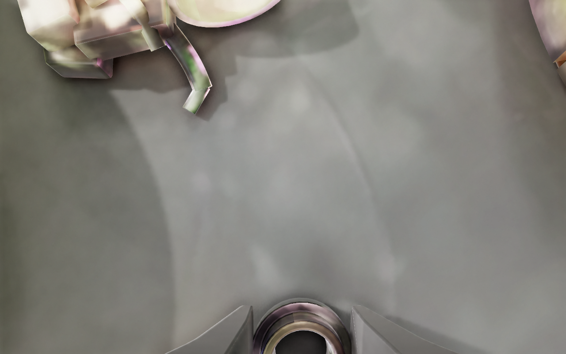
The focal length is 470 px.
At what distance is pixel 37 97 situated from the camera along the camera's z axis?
133 mm

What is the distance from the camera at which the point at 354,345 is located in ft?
0.351

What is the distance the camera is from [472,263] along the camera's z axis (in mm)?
126

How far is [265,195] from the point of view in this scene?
0.422 feet

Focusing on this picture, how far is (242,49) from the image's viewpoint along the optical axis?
0.135 metres

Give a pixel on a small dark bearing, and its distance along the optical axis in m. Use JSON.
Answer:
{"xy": [291, 317], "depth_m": 0.108}

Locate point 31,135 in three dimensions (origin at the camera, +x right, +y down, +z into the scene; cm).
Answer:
(-7.0, -1.2, 13.1)

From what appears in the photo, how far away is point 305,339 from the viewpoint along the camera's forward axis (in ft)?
0.403

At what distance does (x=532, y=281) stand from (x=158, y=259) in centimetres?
9.9

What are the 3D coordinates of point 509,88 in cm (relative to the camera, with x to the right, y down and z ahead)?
(6.4, -2.5, 13.3)

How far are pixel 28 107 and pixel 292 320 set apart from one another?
93 millimetres

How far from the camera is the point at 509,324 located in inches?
4.87

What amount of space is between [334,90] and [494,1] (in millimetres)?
54

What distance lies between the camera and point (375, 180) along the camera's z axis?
129mm
